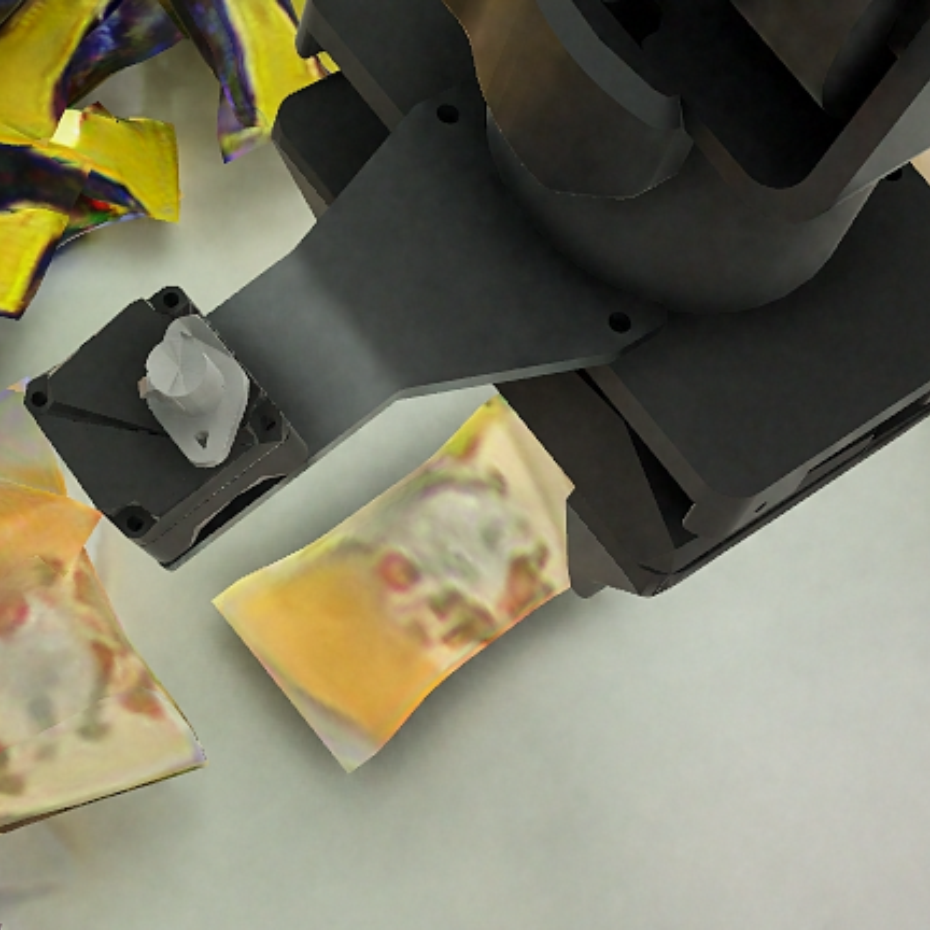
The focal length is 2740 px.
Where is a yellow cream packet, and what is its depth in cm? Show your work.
Location: (416, 565)
Endpoints: (363, 506), (479, 652)
Apparent size = sqrt((479 - 363)**2 + (652 - 506)**2) = 186 px
Real size ~ 3.5 cm
Depth = focal length * real size / apparent size = 2740 * 3.5 / 186 = 51.6 cm
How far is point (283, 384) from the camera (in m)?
0.37
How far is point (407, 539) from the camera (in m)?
0.50
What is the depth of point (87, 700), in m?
0.48
